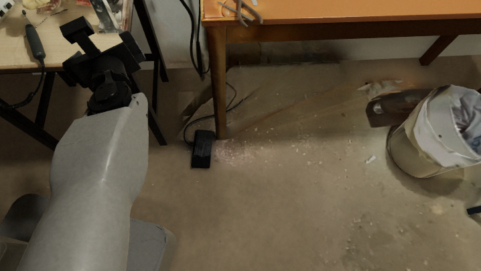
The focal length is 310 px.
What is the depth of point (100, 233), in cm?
33.0
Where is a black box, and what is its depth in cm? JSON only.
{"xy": [204, 156], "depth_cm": 131.0}
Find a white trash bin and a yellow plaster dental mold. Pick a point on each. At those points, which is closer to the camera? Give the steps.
White trash bin: at (467, 135), depth ≈ 123.6 cm
Yellow plaster dental mold: at (31, 1), depth ≈ 71.8 cm
Depths: 71.8 < 123.6
Closer to the camera: yellow plaster dental mold
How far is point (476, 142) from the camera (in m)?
1.202
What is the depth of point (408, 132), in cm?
122.8
